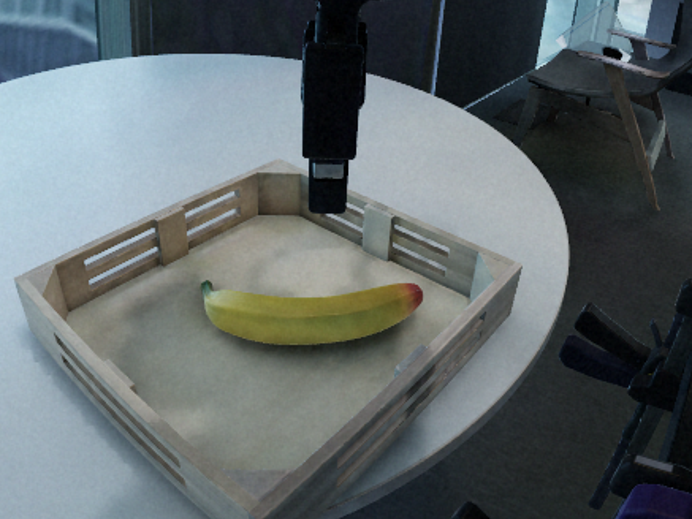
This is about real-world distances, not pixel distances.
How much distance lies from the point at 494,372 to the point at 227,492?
0.776 feet

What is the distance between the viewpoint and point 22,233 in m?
0.563

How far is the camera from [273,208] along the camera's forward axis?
0.608 metres

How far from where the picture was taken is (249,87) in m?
0.950

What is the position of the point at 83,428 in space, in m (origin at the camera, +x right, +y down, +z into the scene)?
(-0.184, 0.120, 0.379)

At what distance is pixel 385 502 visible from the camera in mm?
1164

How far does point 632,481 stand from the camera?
0.260m

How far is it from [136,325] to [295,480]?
22.4 cm

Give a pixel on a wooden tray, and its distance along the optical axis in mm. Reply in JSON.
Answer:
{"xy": [295, 412], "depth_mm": 402}

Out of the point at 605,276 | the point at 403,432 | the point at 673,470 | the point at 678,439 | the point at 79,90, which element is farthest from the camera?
the point at 605,276

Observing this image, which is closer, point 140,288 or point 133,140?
point 140,288

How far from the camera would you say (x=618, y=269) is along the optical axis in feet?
6.144

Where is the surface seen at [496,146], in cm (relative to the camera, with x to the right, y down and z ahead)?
(21.1, -15.8, 80.3)

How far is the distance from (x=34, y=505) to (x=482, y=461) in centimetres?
109.1

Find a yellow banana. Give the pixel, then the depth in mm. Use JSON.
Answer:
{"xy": [282, 322], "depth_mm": 435}

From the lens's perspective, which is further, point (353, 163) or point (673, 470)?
point (353, 163)

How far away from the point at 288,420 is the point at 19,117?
701 mm

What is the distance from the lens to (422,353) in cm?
38.5

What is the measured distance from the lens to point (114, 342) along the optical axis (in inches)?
17.50
